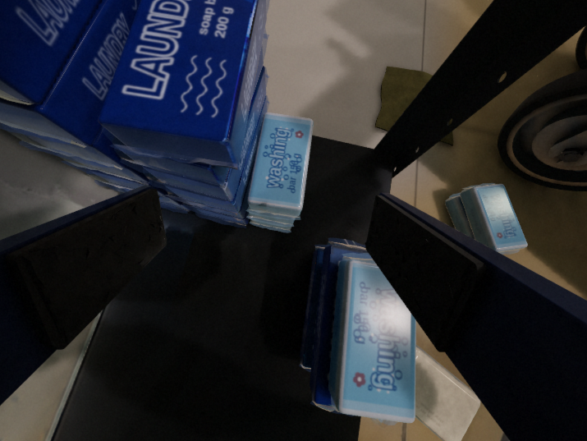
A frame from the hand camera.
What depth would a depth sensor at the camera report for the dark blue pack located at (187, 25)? Approx. 11.0 cm.
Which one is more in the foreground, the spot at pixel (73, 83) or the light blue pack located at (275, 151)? The spot at pixel (73, 83).
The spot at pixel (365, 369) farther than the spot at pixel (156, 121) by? Approx. 4.7 cm.
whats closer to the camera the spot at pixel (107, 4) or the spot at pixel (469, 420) The spot at pixel (107, 4).
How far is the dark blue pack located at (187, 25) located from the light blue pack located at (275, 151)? Approx. 10.8 cm.
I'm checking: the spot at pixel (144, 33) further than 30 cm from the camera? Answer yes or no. No.
